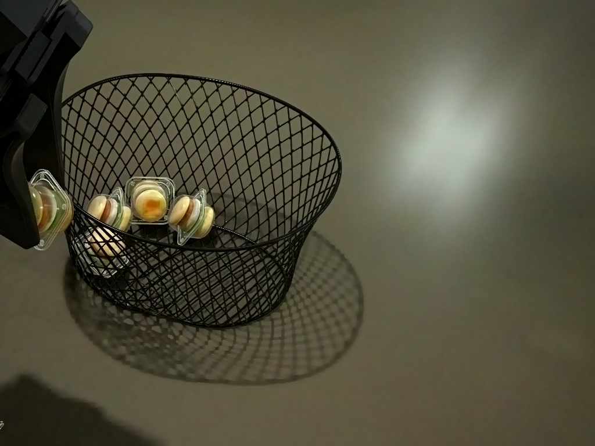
Please tell me the depth of the wrapped snack located at [196, 213] as seen from the camera.
[1] 841 mm
[2] 395 mm
Answer: 1
Tell me which of the spot at pixel [239, 236] and the spot at pixel [314, 58] sits nearer to the lens.
[1] the spot at pixel [239, 236]
[2] the spot at pixel [314, 58]
Answer: 1
what depth is the spot at pixel [479, 106] at
[1] 1052 mm
[2] 611 mm
[3] 355 mm
[4] 206 mm
Answer: 1
Where along the depth axis is the black mesh basket located at [99, 224], counting from the camera?
[1] 711 mm
[2] 334 mm
[3] 1516 mm
Answer: 1
Quick sanity check: the spot at pixel [354, 255] more than 600 mm out from the camera?
[1] No
[2] Yes
Answer: 2
Depth of the spot at pixel [235, 316] from the viewer?
[1] 492 mm
[2] 1350 mm
[3] 815 mm
Answer: 3
What's the distance to the spot at pixel [48, 23] from the camera position?
[1] 2930 mm
[2] 1698 mm
[3] 984 mm
[4] 570 mm
Answer: 4
Give the depth of the spot at pixel [22, 274] relative to the camera.
[1] 815 mm
[2] 2258 mm
[3] 3760 mm
[4] 1357 mm
Answer: 1
